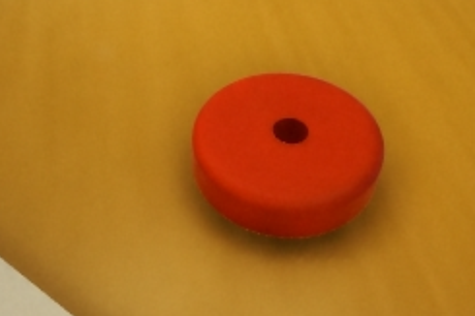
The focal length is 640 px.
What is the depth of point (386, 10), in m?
0.179
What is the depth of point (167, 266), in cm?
10.9
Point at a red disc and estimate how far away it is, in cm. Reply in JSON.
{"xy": [241, 142], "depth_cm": 11.8}
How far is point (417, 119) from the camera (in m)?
0.146
